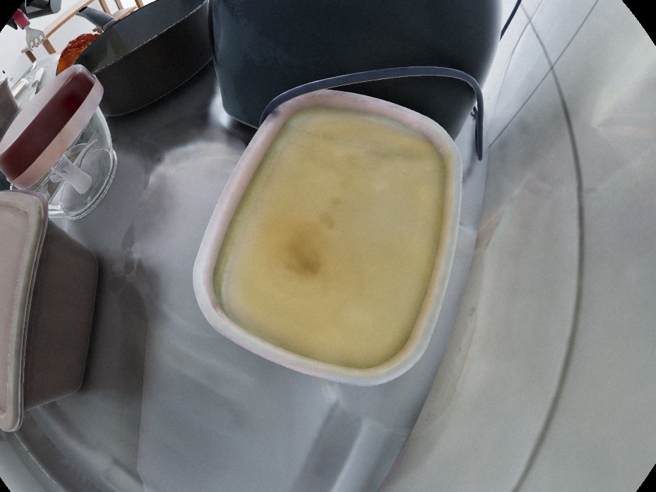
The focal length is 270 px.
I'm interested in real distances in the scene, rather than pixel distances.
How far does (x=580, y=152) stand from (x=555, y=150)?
2.4cm

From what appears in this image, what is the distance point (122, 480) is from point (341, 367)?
21.6 cm

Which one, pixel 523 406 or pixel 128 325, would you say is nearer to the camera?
pixel 523 406

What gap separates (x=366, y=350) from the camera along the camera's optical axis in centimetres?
8.9

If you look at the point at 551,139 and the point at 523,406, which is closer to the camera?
the point at 523,406

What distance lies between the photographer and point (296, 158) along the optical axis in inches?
4.36

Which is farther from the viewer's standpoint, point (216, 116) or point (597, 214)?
point (216, 116)

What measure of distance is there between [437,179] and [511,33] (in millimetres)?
294

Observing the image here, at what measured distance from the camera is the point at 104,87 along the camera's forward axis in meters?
0.167

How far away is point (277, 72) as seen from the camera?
14.0cm

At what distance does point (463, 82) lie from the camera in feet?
0.359

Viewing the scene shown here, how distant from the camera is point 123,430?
0.127 m

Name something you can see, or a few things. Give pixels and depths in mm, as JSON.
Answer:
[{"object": "container", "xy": [61, 285], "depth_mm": 116}, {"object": "round lid", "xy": [75, 97], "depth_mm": 114}, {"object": "black power cord", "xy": [339, 80], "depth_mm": 88}, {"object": "yellow margarine tub", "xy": [353, 233], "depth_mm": 101}]

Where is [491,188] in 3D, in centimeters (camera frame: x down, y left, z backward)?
(-4.6, -12.7, -18.0)

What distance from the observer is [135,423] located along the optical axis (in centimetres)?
13.1

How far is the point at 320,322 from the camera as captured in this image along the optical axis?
0.301ft

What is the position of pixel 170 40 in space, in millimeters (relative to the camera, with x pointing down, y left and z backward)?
(-194, 145, -171)

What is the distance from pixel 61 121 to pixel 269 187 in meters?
0.178
